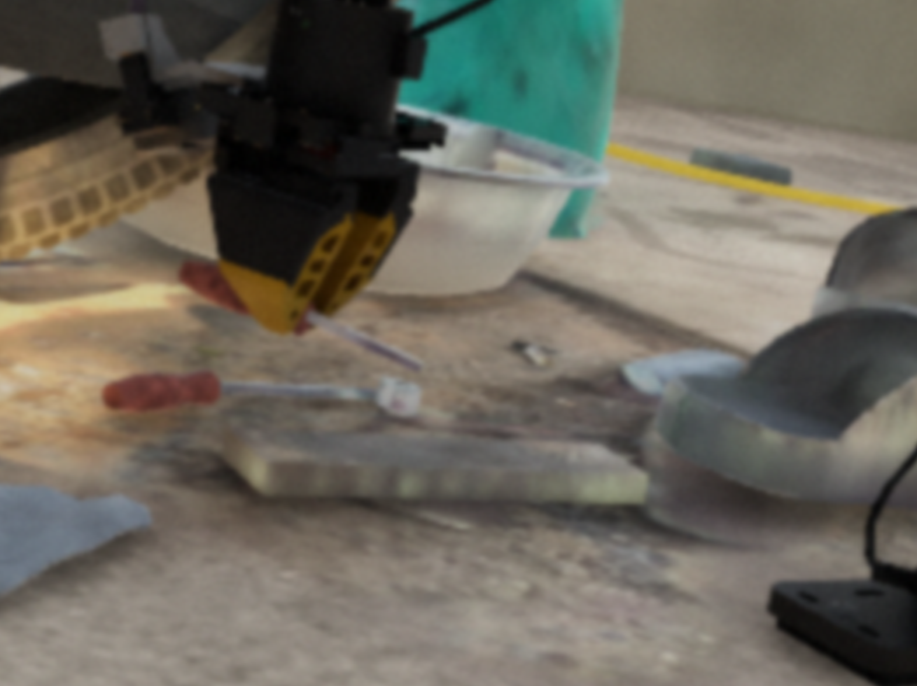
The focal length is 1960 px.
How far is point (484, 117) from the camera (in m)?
1.530
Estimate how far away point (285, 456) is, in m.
0.806
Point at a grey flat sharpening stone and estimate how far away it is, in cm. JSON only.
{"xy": [320, 453], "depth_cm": 82.2}
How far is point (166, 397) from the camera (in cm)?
87.5
